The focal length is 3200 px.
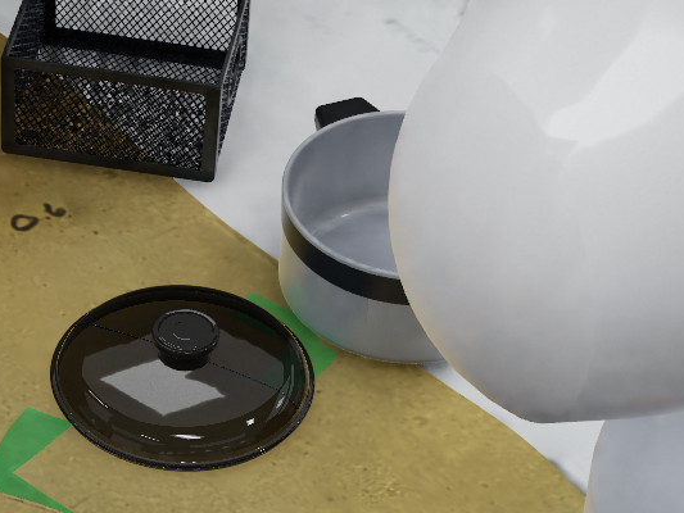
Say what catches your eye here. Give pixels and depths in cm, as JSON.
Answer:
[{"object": "black mesh basket", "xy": [45, 28], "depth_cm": 169.2}, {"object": "dark pot lid", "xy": [240, 371], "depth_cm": 148.3}]

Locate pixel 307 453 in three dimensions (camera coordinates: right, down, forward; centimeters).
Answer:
(-1.6, 9.1, 147.2)

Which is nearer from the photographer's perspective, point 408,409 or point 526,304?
point 526,304

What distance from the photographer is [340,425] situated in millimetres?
1488

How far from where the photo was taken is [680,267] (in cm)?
74.7

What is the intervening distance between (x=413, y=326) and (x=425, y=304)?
0.72 metres

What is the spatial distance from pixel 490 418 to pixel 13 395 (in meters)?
0.22

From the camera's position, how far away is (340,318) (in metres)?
1.51

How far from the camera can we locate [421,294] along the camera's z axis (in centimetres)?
77.8

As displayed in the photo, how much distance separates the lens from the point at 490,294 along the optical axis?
755mm

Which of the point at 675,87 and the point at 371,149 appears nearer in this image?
the point at 675,87

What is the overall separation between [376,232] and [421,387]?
0.354ft

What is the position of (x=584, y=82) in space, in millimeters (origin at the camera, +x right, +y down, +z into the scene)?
(57, -41, 752)

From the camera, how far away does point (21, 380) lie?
1.49 meters

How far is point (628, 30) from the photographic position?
2.488 ft

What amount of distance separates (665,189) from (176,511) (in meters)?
0.72

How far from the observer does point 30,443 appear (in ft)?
4.80

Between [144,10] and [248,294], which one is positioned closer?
[248,294]
